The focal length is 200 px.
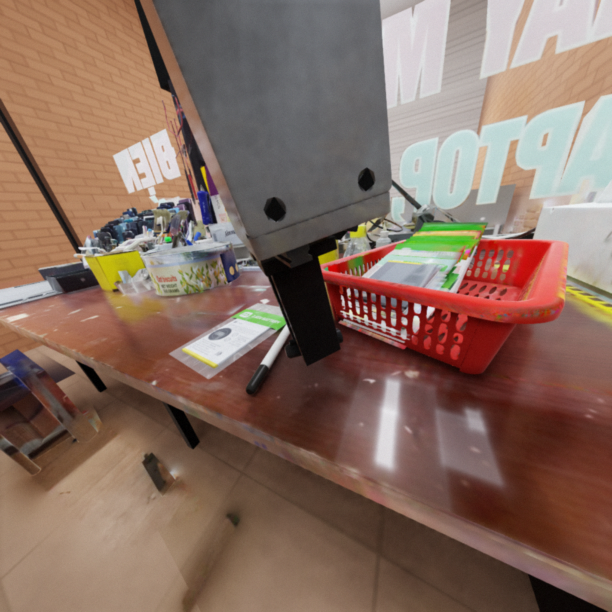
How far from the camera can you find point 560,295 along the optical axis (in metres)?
0.12

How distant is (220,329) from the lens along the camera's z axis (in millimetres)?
261

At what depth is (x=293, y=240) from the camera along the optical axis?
0.05 metres

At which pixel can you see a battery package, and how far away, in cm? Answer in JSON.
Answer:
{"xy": [259, 326], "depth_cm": 25.7}

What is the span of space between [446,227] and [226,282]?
46.0 cm

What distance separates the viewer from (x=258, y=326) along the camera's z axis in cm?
25.9

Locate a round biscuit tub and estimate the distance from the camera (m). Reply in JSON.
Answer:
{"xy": [186, 269], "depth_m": 0.420}

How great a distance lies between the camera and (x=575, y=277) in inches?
10.43

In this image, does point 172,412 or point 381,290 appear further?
point 172,412

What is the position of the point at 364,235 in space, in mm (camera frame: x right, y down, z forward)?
(144, -175, 488)

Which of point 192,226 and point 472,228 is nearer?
point 472,228

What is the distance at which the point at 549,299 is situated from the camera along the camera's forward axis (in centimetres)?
11.4

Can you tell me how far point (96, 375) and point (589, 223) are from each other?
2013mm

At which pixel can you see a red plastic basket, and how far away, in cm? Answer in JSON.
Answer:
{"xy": [545, 303], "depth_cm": 11.1}

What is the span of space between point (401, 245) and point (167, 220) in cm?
73.1

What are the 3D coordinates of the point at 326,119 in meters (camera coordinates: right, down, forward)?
(0.005, -0.043, 0.045)

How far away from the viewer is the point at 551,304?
0.358ft

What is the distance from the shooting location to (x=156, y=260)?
0.41 metres

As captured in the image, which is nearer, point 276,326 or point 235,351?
point 235,351

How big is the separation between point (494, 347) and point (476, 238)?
22.5 cm
